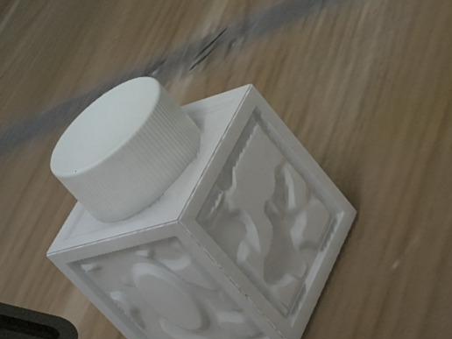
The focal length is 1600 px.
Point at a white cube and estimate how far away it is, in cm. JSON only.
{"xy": [285, 228], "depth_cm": 43.4}
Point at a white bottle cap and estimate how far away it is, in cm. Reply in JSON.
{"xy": [146, 132], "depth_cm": 41.1}
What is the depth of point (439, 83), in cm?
48.2
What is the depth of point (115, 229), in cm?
41.9
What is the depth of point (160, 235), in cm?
40.8
